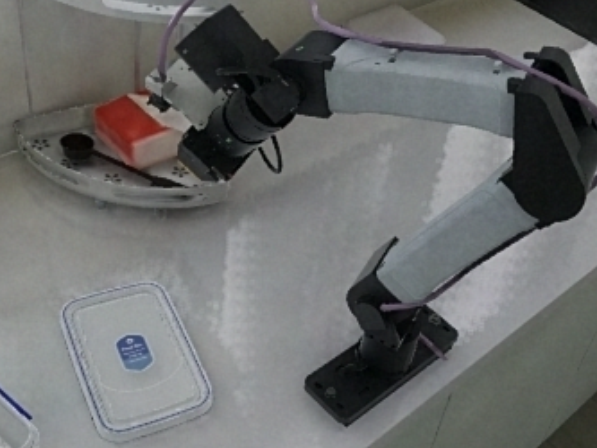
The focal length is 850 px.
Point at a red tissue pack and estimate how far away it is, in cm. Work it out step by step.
Position in the image: (140, 131)
Endpoints: (96, 107), (169, 158)
Span in the image = √((169 - 96)² + (158 - 107)²) = 89 px
True span ≈ 12.2 cm
Depth = focal length · true span / span in the image = 850 · 12.2 / 89 = 116.5 cm
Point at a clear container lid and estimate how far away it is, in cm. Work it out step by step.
Position in the image: (113, 330)
Endpoints: (77, 378), (189, 340)
Span in the image = √((189 - 77)² + (378 - 340)²) = 118 px
True span ≈ 12.5 cm
Depth = focal length · true span / span in the image = 850 · 12.5 / 118 = 90.0 cm
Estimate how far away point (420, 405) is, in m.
0.97
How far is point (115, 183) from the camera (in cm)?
109.0
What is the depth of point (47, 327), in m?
0.96
